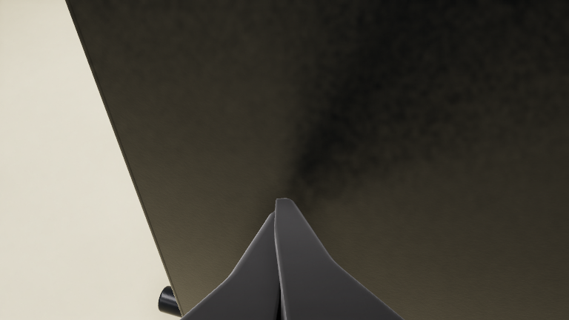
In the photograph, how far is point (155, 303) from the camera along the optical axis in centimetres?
21.8

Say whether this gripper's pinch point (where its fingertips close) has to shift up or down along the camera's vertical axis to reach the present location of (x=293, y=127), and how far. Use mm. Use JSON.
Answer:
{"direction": "up", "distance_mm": 20}

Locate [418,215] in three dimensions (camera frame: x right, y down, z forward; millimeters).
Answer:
(24, 10, 115)

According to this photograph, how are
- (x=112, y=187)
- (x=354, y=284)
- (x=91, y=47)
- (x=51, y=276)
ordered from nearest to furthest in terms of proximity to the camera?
(x=354, y=284)
(x=91, y=47)
(x=51, y=276)
(x=112, y=187)

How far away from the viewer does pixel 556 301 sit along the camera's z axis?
0.399ft

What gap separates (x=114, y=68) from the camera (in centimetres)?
11.0

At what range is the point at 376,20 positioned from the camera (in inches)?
3.36

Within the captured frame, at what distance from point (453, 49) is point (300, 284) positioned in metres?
0.04

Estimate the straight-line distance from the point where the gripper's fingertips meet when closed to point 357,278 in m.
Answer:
0.03

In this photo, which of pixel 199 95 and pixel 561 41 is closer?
pixel 561 41

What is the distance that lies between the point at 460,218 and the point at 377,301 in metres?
0.04

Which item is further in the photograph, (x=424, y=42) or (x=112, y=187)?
(x=112, y=187)

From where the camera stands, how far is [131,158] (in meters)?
0.13

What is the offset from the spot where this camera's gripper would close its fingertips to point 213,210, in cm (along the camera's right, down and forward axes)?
(-1.5, -0.3, 1.3)

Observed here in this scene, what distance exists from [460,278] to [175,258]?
71 mm

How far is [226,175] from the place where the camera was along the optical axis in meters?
0.12

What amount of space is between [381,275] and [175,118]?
0.06 m

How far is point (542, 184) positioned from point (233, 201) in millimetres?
60

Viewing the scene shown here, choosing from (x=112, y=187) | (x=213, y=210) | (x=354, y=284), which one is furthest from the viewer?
(x=112, y=187)

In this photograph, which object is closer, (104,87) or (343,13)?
(343,13)

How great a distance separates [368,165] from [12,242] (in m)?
0.18

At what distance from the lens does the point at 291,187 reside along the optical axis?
0.395ft

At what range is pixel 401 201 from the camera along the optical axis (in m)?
0.11

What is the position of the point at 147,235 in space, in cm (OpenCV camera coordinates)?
(-5.1, 2.8, 23.6)

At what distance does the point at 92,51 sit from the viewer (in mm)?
109

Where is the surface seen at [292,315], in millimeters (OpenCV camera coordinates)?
(1, 17, 68)

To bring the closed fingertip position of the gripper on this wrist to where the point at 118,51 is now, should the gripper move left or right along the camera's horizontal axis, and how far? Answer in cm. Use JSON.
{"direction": "left", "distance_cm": 2.7}
